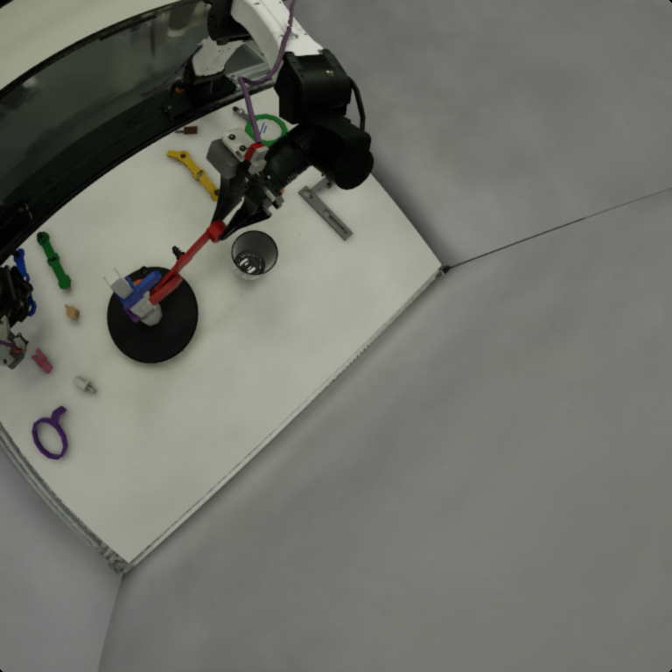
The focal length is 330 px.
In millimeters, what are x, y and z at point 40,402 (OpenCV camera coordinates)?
(-616, 140, 472)

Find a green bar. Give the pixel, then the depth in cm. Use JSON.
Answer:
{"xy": [66, 284], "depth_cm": 49.2}

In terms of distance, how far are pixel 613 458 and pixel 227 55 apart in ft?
2.610

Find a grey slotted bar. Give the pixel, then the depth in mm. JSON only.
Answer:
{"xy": [319, 205], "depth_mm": 732}

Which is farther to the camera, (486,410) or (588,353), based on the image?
(486,410)

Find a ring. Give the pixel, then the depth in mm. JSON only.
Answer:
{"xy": [52, 421], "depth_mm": 455}

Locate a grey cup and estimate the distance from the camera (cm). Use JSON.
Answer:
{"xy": [259, 254], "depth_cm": 67.2}

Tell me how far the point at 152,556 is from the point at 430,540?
0.656m

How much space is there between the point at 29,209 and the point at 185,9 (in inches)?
33.55

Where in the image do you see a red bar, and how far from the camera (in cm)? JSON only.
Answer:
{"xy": [215, 227], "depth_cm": 41.6}

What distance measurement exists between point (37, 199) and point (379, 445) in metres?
0.887

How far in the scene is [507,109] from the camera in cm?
45.9

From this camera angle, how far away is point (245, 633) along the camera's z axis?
0.763 ft

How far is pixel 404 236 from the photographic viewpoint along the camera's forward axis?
2.715ft

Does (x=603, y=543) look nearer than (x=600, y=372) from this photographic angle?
Yes

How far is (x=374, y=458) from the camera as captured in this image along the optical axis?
394 mm

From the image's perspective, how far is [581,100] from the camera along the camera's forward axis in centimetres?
33.8

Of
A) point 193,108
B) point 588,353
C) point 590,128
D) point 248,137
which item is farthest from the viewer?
point 193,108

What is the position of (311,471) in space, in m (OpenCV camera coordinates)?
(-0.037, 0.206, 0.468)

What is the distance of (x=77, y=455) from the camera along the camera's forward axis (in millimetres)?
495

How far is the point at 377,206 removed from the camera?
0.804m

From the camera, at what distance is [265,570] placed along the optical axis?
1.043 ft
